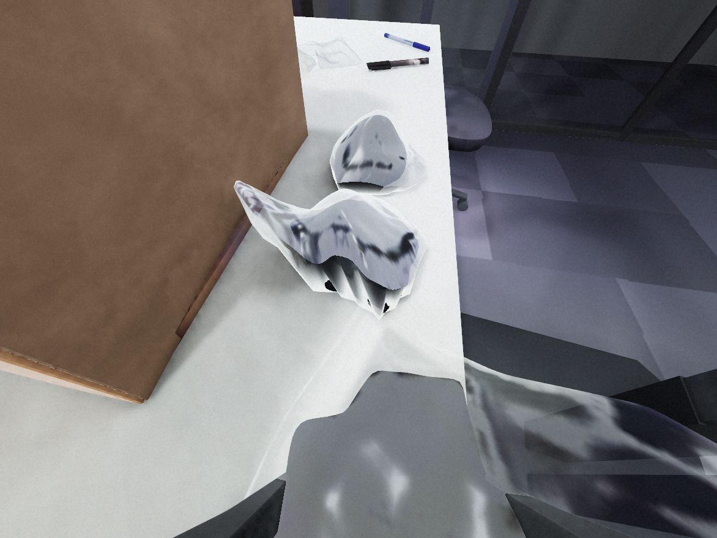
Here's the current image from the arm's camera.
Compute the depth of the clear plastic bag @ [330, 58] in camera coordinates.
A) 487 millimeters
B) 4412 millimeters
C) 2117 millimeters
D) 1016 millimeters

A)

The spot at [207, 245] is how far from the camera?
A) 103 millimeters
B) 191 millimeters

B)

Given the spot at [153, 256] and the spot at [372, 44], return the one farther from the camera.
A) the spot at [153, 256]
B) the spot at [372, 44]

B)

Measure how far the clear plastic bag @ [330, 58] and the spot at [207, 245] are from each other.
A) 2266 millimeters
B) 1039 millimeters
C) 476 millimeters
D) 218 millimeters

C)

